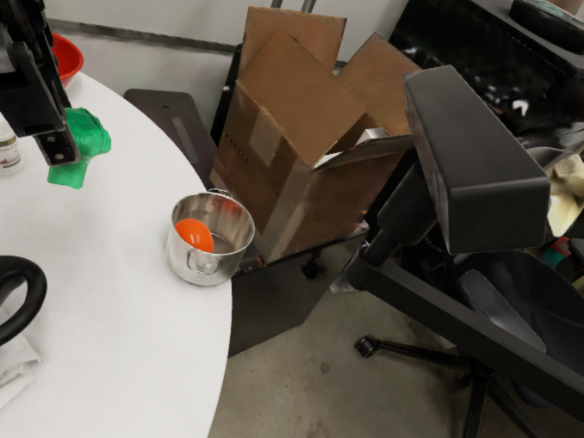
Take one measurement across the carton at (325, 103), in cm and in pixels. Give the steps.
Actual size ≈ 50.6 cm
Opposite edges: (291, 254), (345, 18)
Size in pixels = sqrt((345 - 291)^2 + (254 - 18)^2) = 242 px
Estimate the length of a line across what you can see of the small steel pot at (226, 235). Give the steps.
Actual size ≈ 8.7 cm
Opposite edges: (169, 231), (248, 243)
Size in pixels = sqrt((248 - 169)^2 + (243 - 231)^2) = 80 px
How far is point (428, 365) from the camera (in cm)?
137.7
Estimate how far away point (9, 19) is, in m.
0.188
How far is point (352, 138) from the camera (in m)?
0.887
